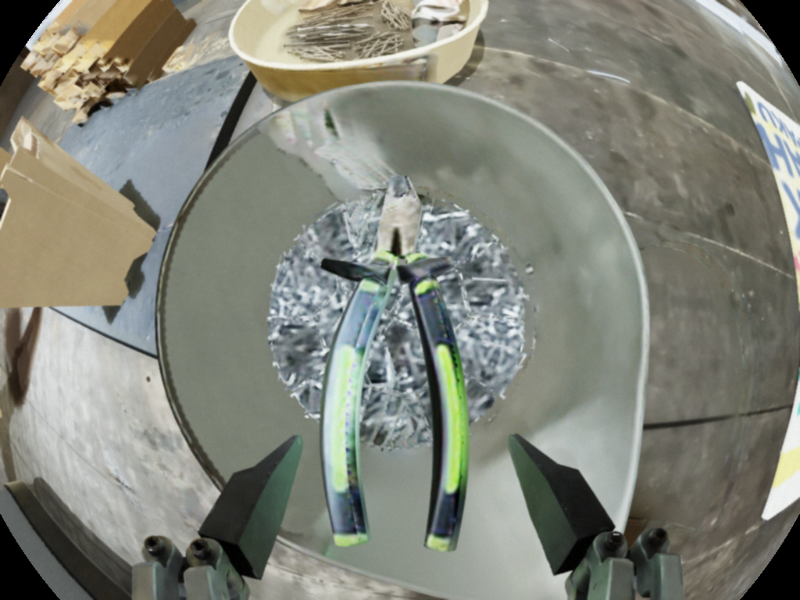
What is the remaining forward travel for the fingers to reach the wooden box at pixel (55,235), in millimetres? The wooden box at pixel (55,235) is 22 millimetres ahead.
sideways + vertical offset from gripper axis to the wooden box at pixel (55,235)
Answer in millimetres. Aligning the claw with the wooden box at pixel (55,235) in the gripper's frame takes 245 millimetres left and 97 millimetres up.
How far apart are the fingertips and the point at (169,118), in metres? Close to 0.398 metres.
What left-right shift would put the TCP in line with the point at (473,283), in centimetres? 4.3 centimetres right or so.
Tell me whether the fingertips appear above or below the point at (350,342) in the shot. In the shot, the fingertips are below the point at (350,342).
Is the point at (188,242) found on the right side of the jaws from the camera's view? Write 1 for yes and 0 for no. 0
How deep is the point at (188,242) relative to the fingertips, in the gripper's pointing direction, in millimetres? Roughly 37 millimetres.
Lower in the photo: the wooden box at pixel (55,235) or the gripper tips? The gripper tips are lower in the photo.
